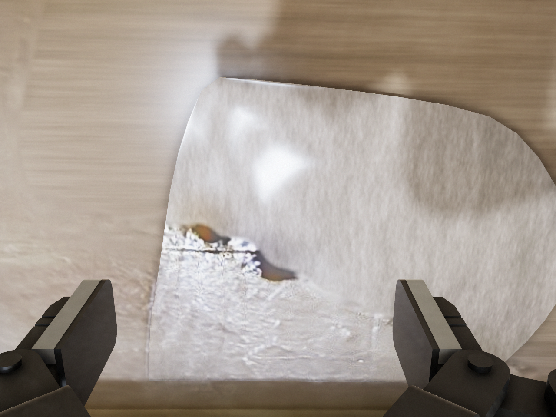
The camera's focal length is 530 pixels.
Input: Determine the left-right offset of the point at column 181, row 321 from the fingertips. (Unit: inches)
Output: Left by 3.4 in.
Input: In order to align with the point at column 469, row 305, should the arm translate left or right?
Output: Right.
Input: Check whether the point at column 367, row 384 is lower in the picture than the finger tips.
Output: Yes.
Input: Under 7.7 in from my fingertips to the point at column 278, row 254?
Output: No.
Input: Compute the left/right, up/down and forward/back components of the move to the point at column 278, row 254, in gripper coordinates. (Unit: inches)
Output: Right by 0.3 in; down by 4.6 in; forward by 11.4 in.
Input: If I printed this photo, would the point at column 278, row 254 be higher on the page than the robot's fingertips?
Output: Yes.
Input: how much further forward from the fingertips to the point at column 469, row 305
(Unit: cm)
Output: About 29.8 cm.
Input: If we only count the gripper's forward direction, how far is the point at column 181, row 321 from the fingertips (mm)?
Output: About 298 mm.
